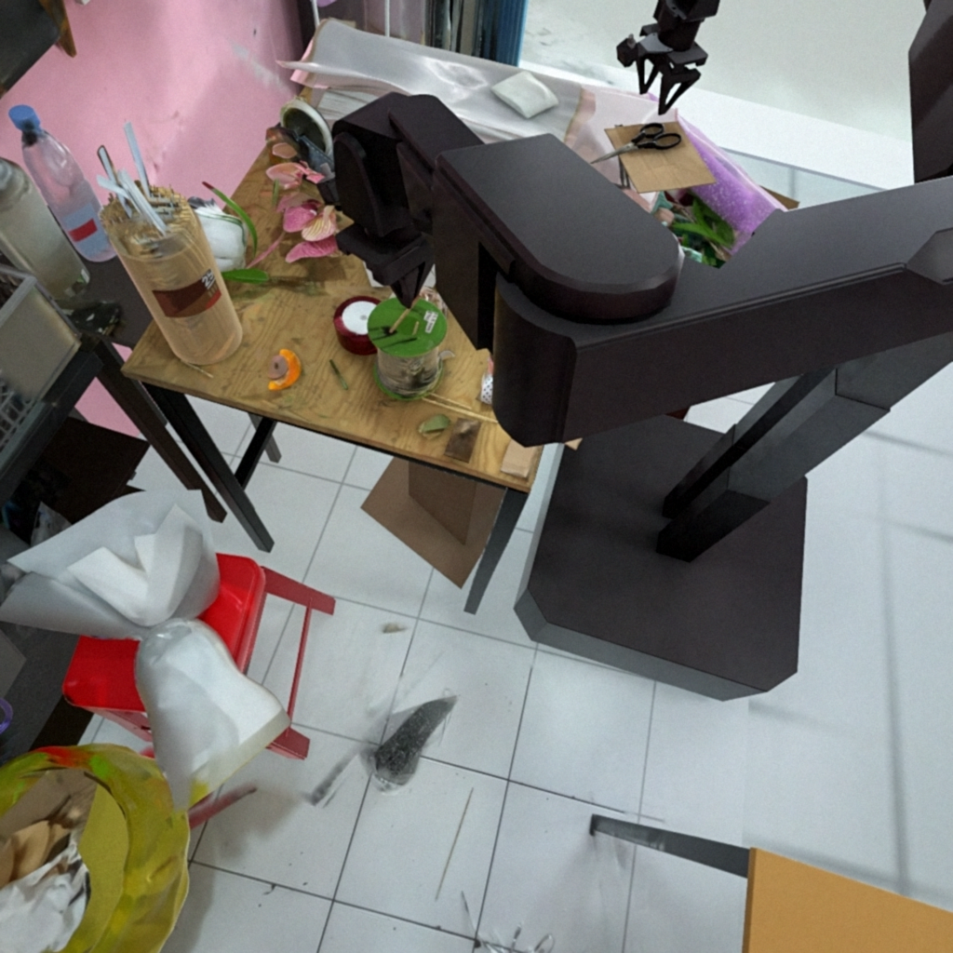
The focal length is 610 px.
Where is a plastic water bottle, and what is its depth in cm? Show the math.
Position in the image: (54, 163)
Endpoints: (48, 205), (88, 181)
Span in pixels = √((88 − 48)² + (205 − 181)²) = 47 px
Real span ≈ 6.6 cm
Distance = focal length × real span ÷ span in pixels = 610 × 6.6 ÷ 47 = 85.7 cm
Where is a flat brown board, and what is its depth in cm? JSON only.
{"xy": [668, 163], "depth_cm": 110.9}
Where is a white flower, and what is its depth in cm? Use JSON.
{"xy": [233, 238], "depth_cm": 86.4}
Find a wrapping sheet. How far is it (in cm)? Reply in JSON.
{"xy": [435, 66], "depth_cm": 114.8}
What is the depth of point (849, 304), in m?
0.328
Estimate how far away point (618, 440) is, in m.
1.513
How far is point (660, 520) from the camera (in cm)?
143.0
